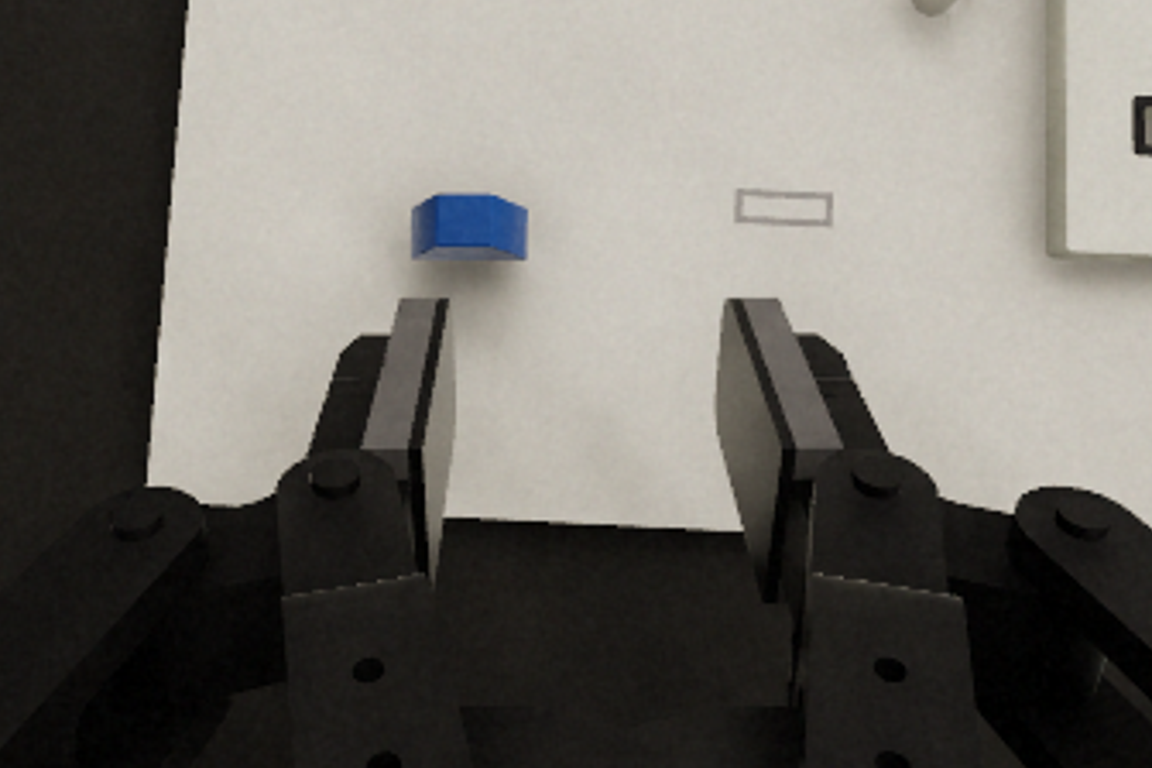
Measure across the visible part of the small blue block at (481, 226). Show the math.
Real size ≈ 2.0 cm
Edge pixels: (411, 226), (527, 226)
Apparent size = 527 - 411 = 116 px
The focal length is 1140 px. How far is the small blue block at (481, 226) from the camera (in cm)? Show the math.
Depth = focal length · real size / apparent size = 1140 · 2.0 / 116 = 19.7 cm
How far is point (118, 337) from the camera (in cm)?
21.4
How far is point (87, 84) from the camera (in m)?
0.220
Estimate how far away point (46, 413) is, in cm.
21.3
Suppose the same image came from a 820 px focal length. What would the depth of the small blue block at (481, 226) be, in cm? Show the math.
Depth = focal length · real size / apparent size = 820 · 2.0 / 116 = 14.1 cm
